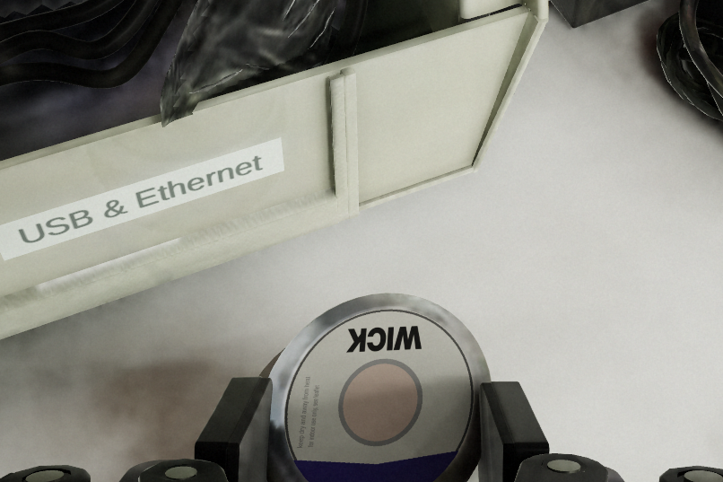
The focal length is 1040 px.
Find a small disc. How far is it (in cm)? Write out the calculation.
Location: (395, 416)
Endpoints: (271, 412), (479, 416)
Size in the image = √((479 - 271)² + (416 - 412)²) = 208 px
True size ≈ 3.8 cm
Depth = focal length · true size / size in the image = 1040 · 3.8 / 208 = 19.0 cm
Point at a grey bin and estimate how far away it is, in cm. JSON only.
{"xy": [449, 92], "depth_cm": 25.5}
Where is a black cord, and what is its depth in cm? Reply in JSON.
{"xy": [714, 92], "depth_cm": 33.7}
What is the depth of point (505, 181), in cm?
32.9
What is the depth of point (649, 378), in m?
0.287
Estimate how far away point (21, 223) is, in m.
0.227
